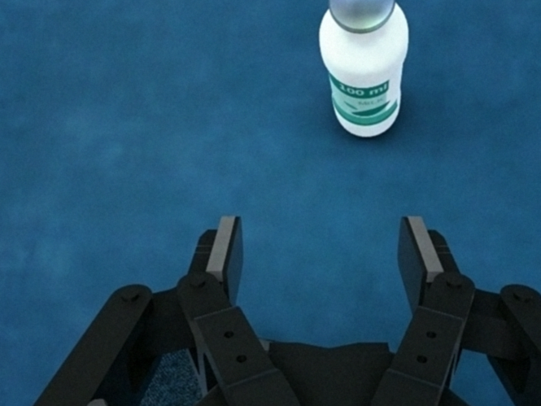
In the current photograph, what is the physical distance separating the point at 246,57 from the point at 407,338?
24.1 cm

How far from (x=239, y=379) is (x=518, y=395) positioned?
79mm

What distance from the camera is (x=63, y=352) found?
319 mm

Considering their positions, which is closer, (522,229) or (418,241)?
(418,241)

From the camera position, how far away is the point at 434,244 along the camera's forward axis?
182 mm

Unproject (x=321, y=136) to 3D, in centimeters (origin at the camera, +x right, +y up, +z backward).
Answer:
(3.1, 3.9, -31.1)

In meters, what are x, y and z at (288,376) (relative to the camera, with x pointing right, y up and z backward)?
(0.004, -0.042, -0.128)

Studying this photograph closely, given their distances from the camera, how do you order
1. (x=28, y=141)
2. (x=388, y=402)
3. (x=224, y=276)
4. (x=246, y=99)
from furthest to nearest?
1. (x=28, y=141)
2. (x=246, y=99)
3. (x=224, y=276)
4. (x=388, y=402)

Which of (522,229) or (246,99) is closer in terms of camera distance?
(522,229)

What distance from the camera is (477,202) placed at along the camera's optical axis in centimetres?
28.7

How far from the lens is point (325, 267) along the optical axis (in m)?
0.298

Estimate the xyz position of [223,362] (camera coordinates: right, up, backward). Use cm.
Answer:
(-1.1, -3.7, -12.4)

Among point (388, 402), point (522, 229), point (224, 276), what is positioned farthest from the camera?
point (522, 229)

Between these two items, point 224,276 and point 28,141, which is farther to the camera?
point 28,141

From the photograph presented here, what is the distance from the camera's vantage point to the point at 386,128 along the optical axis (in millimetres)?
292

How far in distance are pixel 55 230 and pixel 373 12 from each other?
0.778 ft

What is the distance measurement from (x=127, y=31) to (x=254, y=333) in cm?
27.5

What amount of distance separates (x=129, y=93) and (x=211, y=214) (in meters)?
0.097

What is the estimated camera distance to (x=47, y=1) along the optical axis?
1.197ft

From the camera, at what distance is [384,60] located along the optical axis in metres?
0.210

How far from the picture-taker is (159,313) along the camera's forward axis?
0.156 metres

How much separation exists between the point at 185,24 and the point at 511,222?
232 mm

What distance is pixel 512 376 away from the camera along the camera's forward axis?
5.81 inches
